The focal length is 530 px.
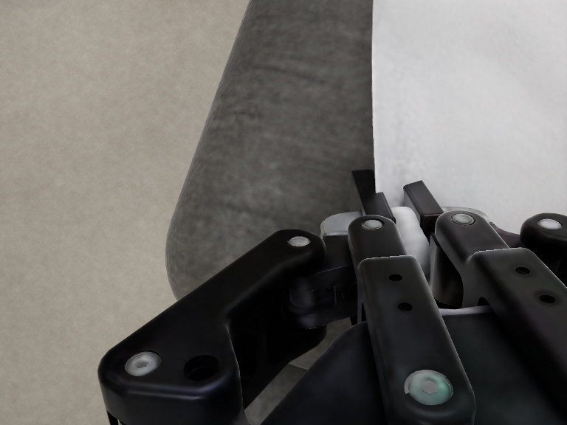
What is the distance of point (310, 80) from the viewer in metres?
0.215

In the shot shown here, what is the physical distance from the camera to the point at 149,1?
0.686 metres

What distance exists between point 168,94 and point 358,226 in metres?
0.603

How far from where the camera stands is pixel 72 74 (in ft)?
2.242

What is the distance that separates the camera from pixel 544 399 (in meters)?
0.078

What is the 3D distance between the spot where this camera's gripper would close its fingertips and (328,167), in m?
0.042

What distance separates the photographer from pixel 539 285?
0.305ft

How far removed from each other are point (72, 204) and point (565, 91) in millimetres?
617

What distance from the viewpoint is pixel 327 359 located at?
0.291 ft

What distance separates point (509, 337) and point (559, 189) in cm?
10.4

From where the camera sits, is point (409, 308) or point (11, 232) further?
point (11, 232)

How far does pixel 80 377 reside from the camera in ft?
2.206

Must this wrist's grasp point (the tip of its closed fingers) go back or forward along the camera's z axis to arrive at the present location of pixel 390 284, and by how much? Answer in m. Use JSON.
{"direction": "back", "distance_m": 0.076}

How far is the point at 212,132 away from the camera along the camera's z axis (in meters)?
0.237

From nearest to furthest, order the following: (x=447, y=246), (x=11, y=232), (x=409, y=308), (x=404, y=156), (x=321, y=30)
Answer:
(x=409, y=308) → (x=447, y=246) → (x=404, y=156) → (x=321, y=30) → (x=11, y=232)

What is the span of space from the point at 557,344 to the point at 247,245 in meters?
0.144

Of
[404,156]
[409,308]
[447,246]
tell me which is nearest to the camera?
[409,308]

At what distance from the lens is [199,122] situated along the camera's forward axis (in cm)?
68.2

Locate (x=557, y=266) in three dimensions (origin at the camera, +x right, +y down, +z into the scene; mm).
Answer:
(63, 12, 121)

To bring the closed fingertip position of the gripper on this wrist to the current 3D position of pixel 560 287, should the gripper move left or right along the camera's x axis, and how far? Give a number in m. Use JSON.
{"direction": "right", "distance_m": 0.017}

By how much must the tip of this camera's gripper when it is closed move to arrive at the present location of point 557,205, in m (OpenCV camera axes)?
(0.059, 0.002, 0.001)

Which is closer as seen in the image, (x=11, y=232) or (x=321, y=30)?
(x=321, y=30)

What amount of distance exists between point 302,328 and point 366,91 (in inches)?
4.58

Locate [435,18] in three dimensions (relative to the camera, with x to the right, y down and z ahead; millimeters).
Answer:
(48, -62, 168)

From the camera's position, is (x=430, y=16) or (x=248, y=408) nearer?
(x=430, y=16)

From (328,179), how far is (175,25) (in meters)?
0.552

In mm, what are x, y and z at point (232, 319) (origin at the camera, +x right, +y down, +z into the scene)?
(-10, 20, 99)
